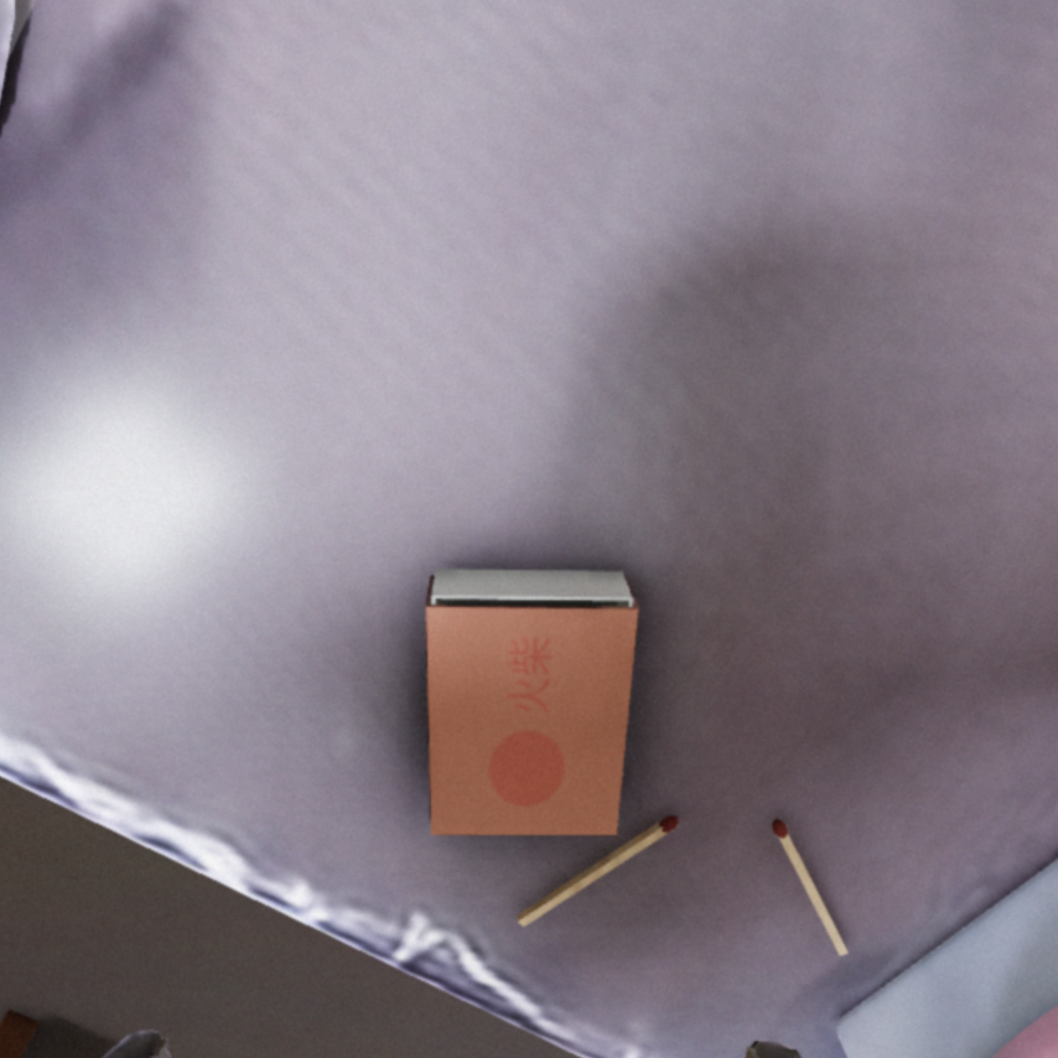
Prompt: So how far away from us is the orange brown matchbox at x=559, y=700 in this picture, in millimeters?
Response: 143 millimeters

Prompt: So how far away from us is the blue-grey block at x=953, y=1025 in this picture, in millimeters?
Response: 175 millimeters

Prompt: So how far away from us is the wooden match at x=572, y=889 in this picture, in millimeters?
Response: 177 millimeters

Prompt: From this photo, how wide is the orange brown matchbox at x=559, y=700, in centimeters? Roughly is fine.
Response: 4 centimeters

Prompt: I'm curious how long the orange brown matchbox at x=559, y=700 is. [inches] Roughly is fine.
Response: 2 inches

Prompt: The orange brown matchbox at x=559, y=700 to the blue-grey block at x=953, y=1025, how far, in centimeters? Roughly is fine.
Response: 12 centimeters

